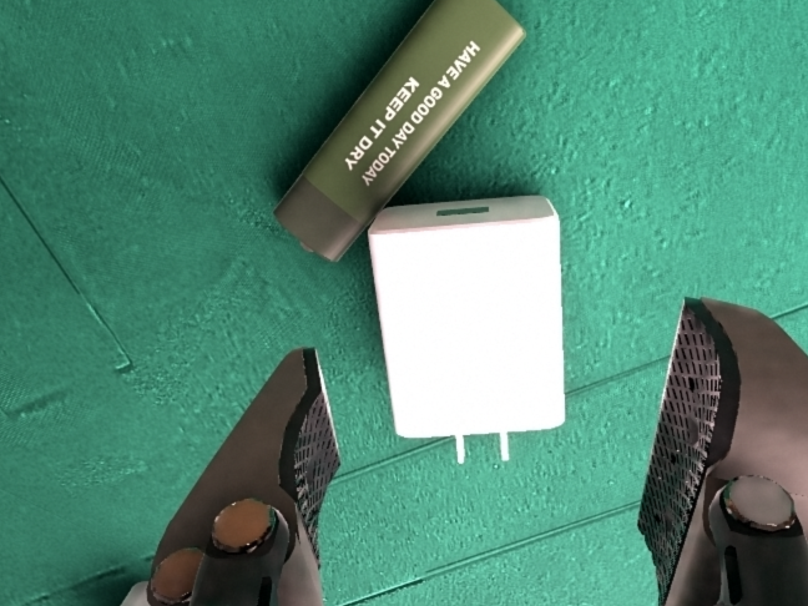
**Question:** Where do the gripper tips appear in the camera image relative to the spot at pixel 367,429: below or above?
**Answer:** Above

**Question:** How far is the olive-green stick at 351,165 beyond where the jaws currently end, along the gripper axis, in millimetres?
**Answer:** 56 mm

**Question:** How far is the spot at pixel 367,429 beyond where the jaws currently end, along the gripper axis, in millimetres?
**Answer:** 39 mm

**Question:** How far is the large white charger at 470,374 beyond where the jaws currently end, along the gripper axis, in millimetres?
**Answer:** 22 mm

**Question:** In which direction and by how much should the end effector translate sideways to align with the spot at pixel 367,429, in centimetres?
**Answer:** Left 3.9 cm

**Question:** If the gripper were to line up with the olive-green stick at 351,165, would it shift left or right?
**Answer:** Left

